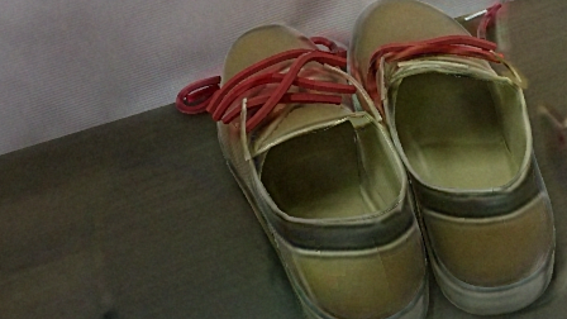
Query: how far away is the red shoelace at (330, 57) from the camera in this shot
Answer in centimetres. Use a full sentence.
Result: The distance from the camera to the red shoelace at (330, 57) is 55.3 centimetres.
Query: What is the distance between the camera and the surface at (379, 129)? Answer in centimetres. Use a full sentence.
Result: From the lens, the surface at (379, 129) is about 52.1 centimetres away.
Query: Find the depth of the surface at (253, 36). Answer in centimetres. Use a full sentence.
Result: Judging by eye, the surface at (253, 36) is 63.9 centimetres from the camera.
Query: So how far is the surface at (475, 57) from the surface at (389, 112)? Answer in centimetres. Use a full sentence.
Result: The distance of the surface at (475, 57) from the surface at (389, 112) is about 6.7 centimetres.
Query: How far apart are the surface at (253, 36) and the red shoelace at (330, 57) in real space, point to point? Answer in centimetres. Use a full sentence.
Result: distance from the surface at (253, 36) to the red shoelace at (330, 57) is roughly 10.4 centimetres
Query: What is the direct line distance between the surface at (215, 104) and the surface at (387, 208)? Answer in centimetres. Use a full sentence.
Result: The distance separating the surface at (215, 104) and the surface at (387, 208) is roughly 14.4 centimetres.
